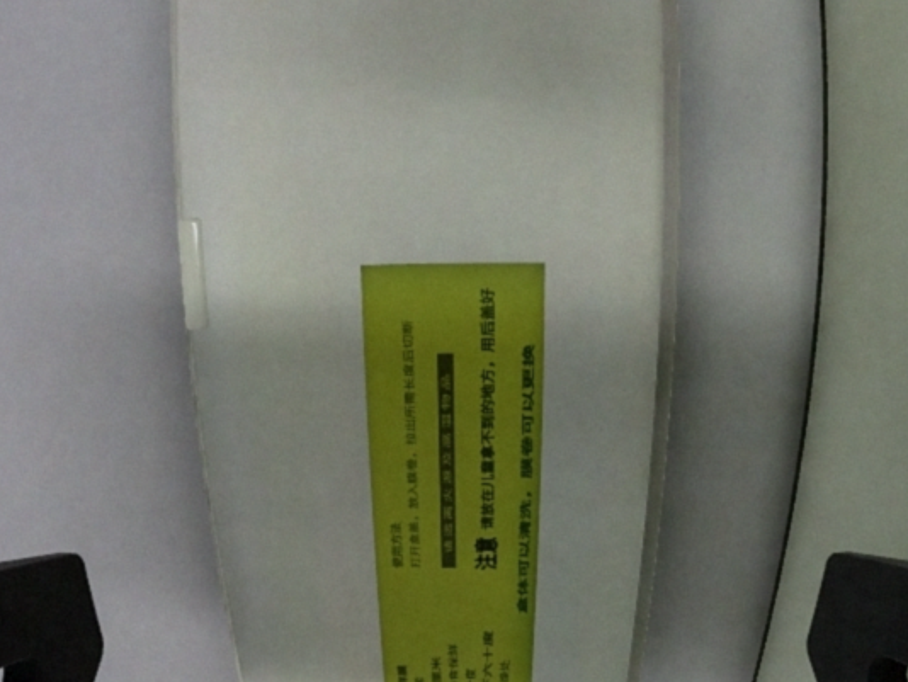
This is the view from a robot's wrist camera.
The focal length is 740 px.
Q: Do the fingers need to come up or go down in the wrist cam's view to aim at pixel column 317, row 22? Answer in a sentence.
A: Move the hand up.
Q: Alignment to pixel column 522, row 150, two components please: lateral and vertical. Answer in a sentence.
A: Shift it 10 millimeters right and 52 millimeters up.
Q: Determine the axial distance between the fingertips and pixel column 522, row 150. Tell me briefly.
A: 41 millimeters or so.
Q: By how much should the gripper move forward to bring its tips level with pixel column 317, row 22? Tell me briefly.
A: 42 millimeters from the fingertips.
